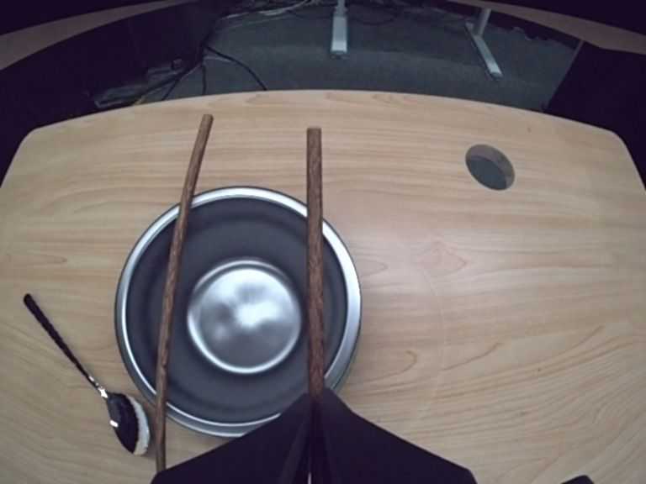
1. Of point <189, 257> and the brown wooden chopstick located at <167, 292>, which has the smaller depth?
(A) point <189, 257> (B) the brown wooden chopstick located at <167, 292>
(B) the brown wooden chopstick located at <167, 292>
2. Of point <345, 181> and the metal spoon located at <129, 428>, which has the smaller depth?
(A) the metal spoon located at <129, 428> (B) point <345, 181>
(A) the metal spoon located at <129, 428>
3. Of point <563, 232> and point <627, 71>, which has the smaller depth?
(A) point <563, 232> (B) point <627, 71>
(A) point <563, 232>
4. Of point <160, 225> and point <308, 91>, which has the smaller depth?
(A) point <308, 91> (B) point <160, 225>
(B) point <160, 225>
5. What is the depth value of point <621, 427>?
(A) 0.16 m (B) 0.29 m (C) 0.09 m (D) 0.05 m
(A) 0.16 m
